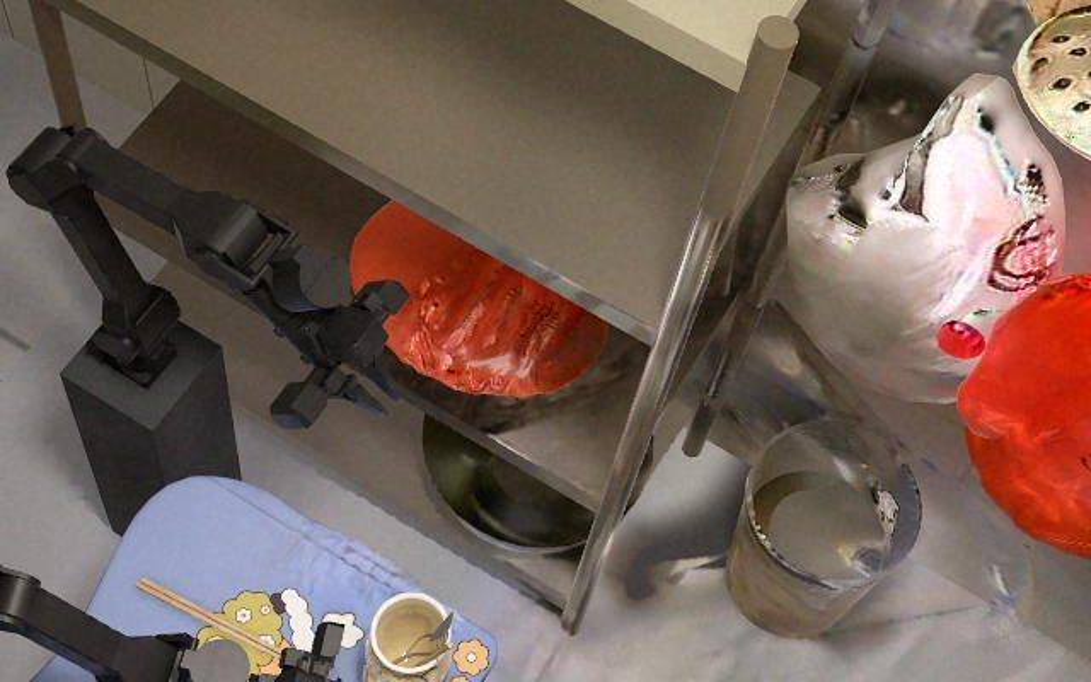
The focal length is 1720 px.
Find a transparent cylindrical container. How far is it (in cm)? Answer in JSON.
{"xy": [820, 502], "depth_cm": 246.9}
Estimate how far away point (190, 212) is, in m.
1.695
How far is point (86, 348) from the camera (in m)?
2.122
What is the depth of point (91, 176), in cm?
172.6
